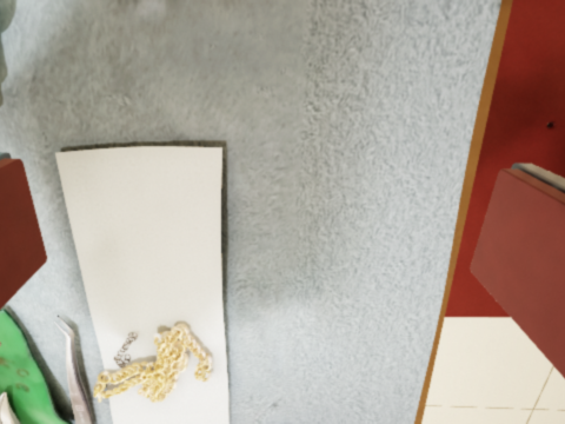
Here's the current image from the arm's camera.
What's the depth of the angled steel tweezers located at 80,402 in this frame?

It's about 8.7 in away.

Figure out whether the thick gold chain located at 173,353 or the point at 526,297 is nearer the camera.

the point at 526,297

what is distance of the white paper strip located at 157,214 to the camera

Roughly 6.9 in.

